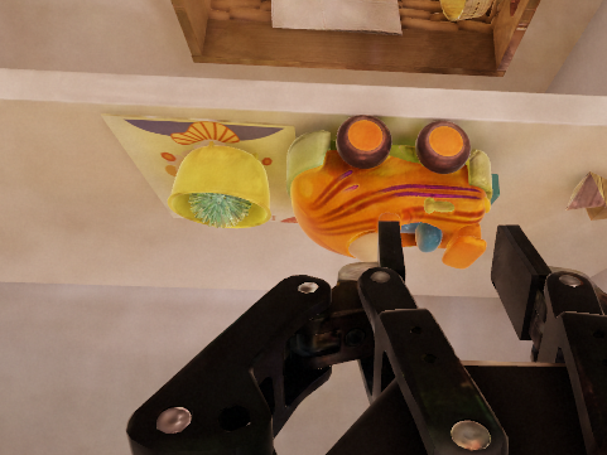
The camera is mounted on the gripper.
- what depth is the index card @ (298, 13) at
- 48.2 centimetres
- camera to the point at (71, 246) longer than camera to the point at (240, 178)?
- yep
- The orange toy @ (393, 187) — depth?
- 26.3 centimetres
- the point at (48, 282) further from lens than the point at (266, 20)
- yep
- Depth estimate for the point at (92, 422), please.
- 60.4 centimetres
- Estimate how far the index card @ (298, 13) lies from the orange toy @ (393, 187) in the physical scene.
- 28.9 centimetres
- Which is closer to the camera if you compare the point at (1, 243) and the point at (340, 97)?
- the point at (340, 97)
